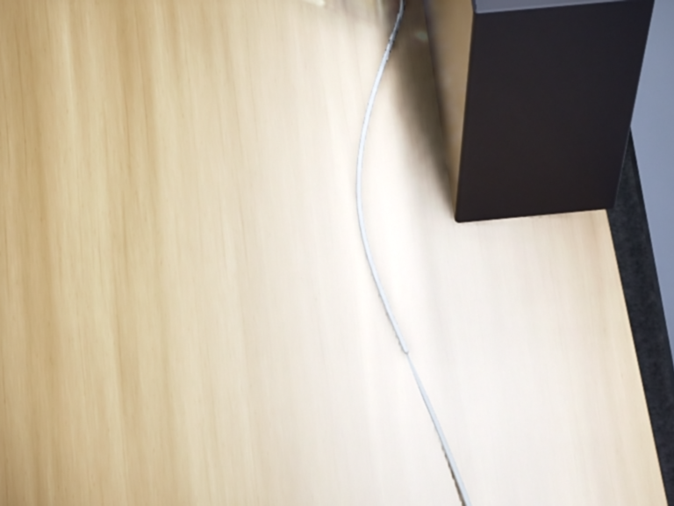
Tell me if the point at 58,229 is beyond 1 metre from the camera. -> yes
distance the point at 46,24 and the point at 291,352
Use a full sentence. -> The point at 291,352 lies at a distance from the point at 46,24 of about 0.38 metres.
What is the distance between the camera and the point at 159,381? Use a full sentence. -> The estimated depth of the point at 159,381 from the camera is 2.30 metres.
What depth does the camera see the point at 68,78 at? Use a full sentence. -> Measured from the camera, the point at 68,78 is 2.43 metres away.
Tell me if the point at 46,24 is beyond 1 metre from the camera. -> yes
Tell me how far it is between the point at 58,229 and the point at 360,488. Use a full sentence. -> A straight line from the point at 58,229 to the point at 360,488 would be 0.34 metres long.
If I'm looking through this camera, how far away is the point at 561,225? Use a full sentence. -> The point at 561,225 lies at roughly 2.36 metres from the camera.
